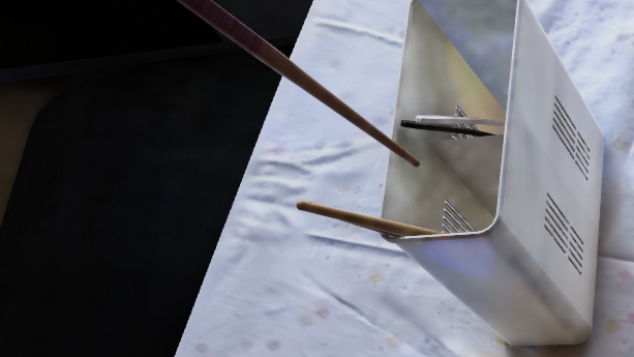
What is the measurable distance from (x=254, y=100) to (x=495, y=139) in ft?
4.22

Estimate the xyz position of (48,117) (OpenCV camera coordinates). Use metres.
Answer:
(-0.425, -0.096, 2.200)

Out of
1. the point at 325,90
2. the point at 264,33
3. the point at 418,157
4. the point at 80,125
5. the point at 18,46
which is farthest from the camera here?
the point at 80,125

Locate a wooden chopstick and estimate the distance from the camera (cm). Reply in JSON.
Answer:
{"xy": [340, 108], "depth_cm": 61.2}

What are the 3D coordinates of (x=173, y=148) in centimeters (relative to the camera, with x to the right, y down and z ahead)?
(-21.1, -4.4, 204.4)

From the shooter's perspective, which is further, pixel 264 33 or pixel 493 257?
pixel 264 33

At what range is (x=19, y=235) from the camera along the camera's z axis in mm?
2113

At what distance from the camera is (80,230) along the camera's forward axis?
2059 mm

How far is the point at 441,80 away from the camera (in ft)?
2.57

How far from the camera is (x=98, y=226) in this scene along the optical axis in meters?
2.04

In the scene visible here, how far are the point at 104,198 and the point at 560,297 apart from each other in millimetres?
1384

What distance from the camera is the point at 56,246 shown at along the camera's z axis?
206.6cm

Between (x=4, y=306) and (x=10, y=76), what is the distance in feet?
1.37

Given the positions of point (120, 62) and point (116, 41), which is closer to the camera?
point (116, 41)

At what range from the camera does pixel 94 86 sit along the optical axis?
2182 millimetres

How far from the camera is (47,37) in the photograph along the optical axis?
1979 millimetres

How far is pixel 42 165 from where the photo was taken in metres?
2.16

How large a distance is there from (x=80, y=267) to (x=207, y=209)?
0.22m
